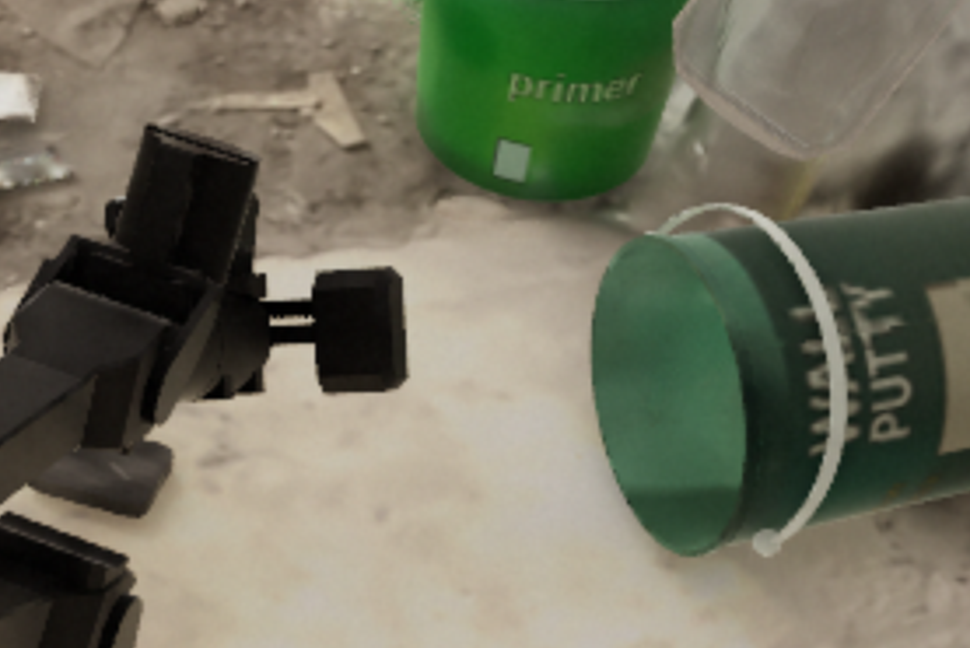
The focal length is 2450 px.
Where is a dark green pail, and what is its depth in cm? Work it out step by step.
Position in the image: (712, 338)
Edges: (829, 213), (837, 521)
Size in the image = √((837 - 829)² + (521 - 213)²) = 308 px
Physical size ≈ 16.8 cm
Depth = focal length · physical size / size in the image = 2450 · 16.8 / 308 = 133.6 cm
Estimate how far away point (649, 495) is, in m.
1.411
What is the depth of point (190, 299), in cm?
111.3
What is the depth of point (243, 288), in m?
1.208
